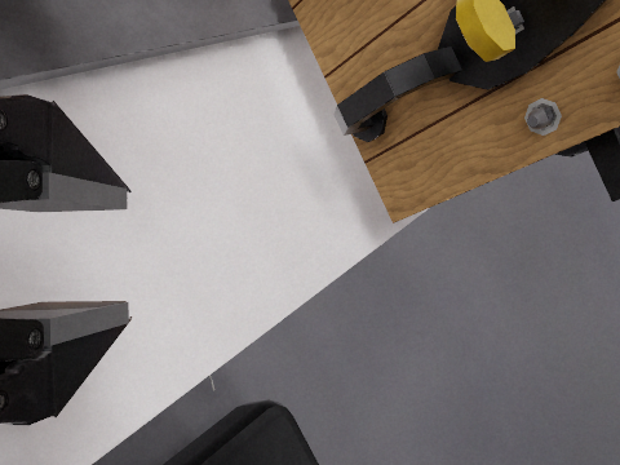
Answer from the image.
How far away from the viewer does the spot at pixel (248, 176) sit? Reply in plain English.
From where the picture was taken, the spot at pixel (248, 176) is about 31.2 cm away.
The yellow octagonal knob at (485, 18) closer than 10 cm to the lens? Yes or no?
No.
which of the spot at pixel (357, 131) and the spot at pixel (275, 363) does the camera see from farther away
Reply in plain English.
Out of the spot at pixel (357, 131) and the spot at pixel (275, 363), the one further from the camera is the spot at pixel (275, 363).
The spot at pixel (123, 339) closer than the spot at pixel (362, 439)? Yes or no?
Yes.
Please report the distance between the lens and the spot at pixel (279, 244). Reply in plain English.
The spot at pixel (279, 244) is at a depth of 31.1 cm.
